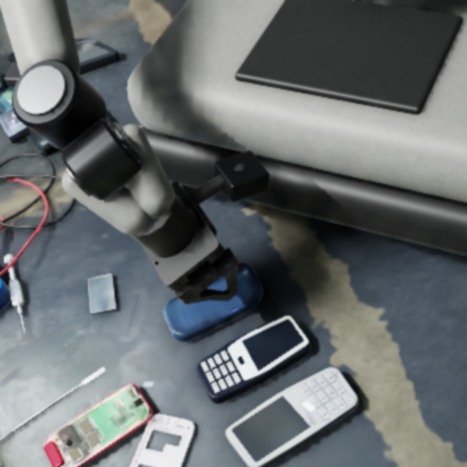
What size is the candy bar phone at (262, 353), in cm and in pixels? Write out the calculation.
True span ≈ 12.0 cm
Edges: (202, 383), (305, 332)
Apparent span = √((305 − 202)² + (383 − 332)²) = 115 px
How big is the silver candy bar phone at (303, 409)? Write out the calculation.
True span ≈ 12.8 cm
Edges: (238, 453), (347, 381)
Apparent span = √((347 − 238)² + (453 − 381)²) = 131 px
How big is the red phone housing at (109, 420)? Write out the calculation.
True span ≈ 10.9 cm
Edges: (50, 461), (144, 398)
Apparent span = √((144 − 50)² + (461 − 398)²) = 113 px
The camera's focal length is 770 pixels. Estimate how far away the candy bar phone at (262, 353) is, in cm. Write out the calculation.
Depth = focal length × true span / apparent span = 770 × 12.0 / 115 = 80.3 cm
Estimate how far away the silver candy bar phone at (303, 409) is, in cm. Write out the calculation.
Depth = focal length × true span / apparent span = 770 × 12.8 / 131 = 75.2 cm
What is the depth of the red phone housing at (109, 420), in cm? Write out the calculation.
Depth = focal length × true span / apparent span = 770 × 10.9 / 113 = 74.3 cm
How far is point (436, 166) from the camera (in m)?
0.72
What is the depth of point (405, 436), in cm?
74.2
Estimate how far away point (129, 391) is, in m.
0.80
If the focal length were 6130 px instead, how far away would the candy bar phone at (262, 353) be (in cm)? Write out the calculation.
Depth = focal length × true span / apparent span = 6130 × 12.0 / 115 = 639.7 cm
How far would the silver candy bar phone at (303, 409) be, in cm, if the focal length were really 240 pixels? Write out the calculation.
Depth = focal length × true span / apparent span = 240 × 12.8 / 131 = 23.5 cm
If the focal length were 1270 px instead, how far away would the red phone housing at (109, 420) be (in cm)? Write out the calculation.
Depth = focal length × true span / apparent span = 1270 × 10.9 / 113 = 122.5 cm
